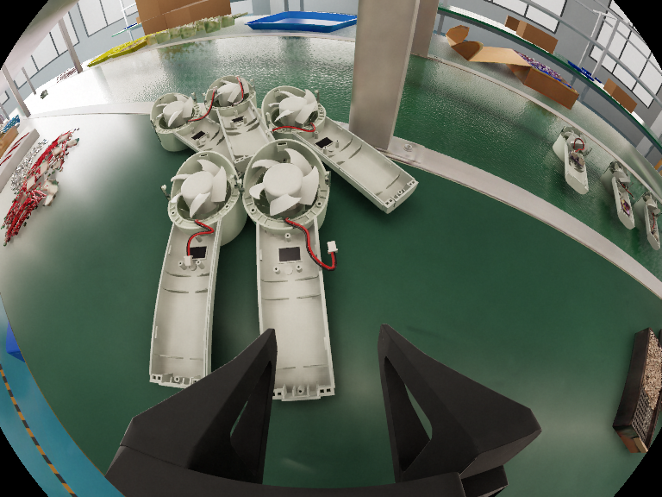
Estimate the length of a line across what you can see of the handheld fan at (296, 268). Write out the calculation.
Real size ≈ 5.2 cm
Edge pixels: (256, 272), (336, 265)
Size in the image = √((336 - 256)² + (272 - 265)²) = 80 px
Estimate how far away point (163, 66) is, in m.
0.478
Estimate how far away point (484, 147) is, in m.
0.289
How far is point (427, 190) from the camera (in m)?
0.240
